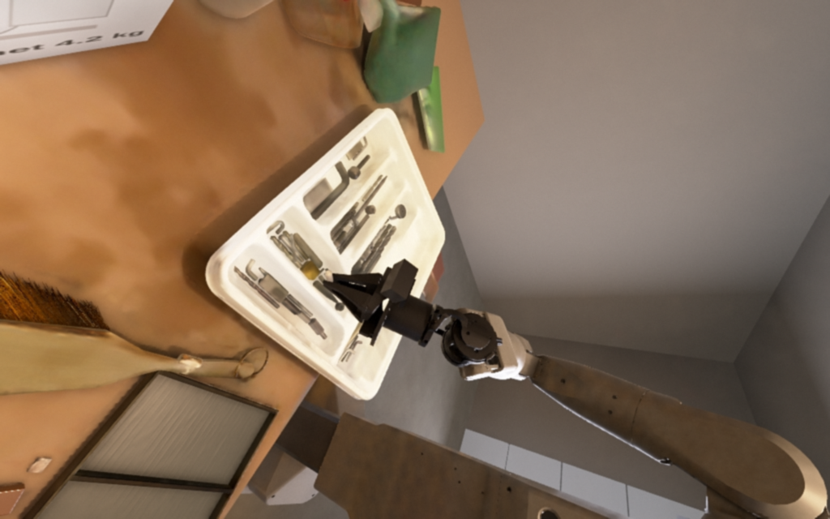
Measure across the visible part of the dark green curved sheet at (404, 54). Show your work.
Physical size ≈ 12.9 cm
Edge pixels: (368, 49), (434, 58)
Size in the image = √((434 − 368)² + (58 − 49)²) = 67 px
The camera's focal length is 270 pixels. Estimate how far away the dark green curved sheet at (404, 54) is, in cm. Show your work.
Distance from the camera = focal length × physical size ÷ size in the image = 270 × 12.9 ÷ 67 = 52.0 cm
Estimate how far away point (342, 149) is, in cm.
38.3
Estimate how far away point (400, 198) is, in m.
0.553
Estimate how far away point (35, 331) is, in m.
0.184
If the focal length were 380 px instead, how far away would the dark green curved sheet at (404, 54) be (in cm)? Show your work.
Distance from the camera = focal length × physical size ÷ size in the image = 380 × 12.9 ÷ 67 = 73.2 cm
